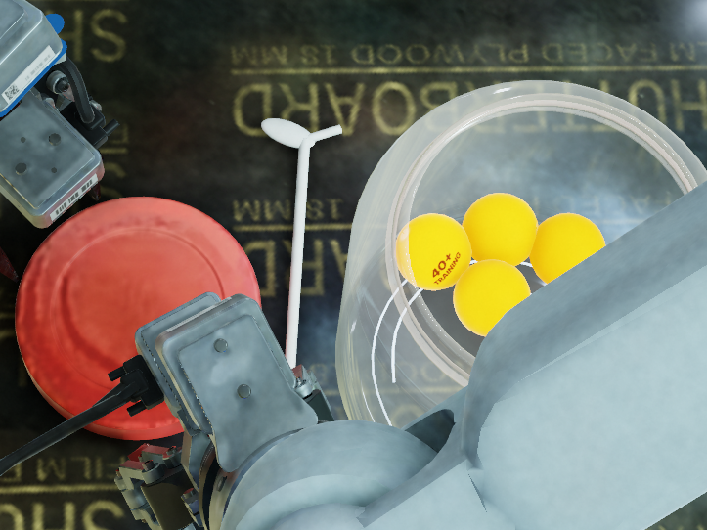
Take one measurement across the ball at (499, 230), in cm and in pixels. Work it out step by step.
Actual size ≈ 3.6 cm
Endpoints: (496, 259), (503, 193)
Apparent size = sqrt((503 - 496)^2 + (259 - 193)^2) = 66 px
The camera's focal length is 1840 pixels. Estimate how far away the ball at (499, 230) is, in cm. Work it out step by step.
Depth = focal length * actual size / apparent size = 1840 * 3.6 / 66 = 100.4 cm
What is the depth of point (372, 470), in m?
0.631
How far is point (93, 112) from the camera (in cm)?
83.2
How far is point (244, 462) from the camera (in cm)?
70.6
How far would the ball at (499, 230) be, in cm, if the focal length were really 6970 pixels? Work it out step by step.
Depth = focal length * actual size / apparent size = 6970 * 3.6 / 66 = 380.2 cm
